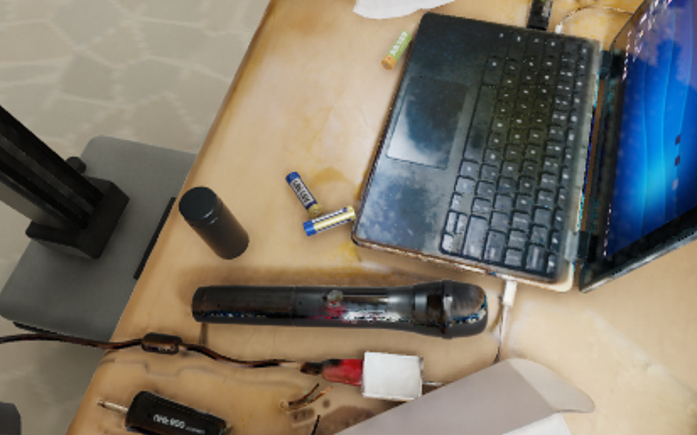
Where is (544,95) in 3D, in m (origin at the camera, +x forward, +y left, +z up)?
(0.534, -0.209, 0.129)

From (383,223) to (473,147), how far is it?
0.121m

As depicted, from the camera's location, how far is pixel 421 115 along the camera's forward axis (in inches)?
21.37

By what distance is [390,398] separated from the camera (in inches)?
16.89

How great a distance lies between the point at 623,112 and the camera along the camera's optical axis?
464 mm

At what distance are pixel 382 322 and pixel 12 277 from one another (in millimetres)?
1081

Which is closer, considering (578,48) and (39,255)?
(578,48)

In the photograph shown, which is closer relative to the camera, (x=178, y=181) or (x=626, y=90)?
(x=626, y=90)

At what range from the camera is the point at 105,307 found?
1.164 m

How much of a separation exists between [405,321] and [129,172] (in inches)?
41.27

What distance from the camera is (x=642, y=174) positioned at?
392 millimetres

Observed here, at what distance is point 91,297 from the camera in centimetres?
117.8

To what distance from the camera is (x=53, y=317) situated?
46.21 inches

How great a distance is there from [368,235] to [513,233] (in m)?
0.134

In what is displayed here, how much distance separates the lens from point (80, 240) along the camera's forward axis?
1.145m

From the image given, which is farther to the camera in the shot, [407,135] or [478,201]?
[407,135]

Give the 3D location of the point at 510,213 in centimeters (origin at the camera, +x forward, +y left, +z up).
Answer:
(48.4, -15.5, 0.4)

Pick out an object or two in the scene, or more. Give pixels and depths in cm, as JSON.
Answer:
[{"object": "black laptop", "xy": [478, 209], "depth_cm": 48.9}, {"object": "white adapter", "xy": [400, 378], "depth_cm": 43.2}]
